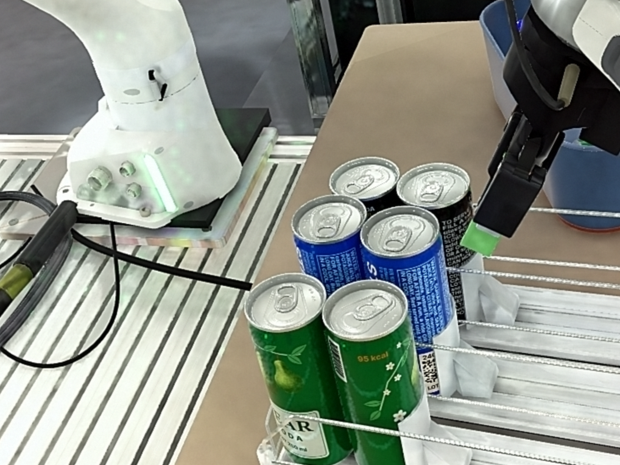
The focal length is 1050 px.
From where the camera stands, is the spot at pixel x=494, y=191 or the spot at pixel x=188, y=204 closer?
The spot at pixel x=494, y=191.
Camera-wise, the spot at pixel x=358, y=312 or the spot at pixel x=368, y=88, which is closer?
The spot at pixel x=358, y=312.
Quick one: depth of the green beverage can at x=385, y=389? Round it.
64 centimetres.
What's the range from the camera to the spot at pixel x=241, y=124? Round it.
132 centimetres.
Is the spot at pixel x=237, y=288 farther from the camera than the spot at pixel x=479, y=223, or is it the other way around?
The spot at pixel x=237, y=288.
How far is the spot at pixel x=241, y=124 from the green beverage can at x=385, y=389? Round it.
74 centimetres.
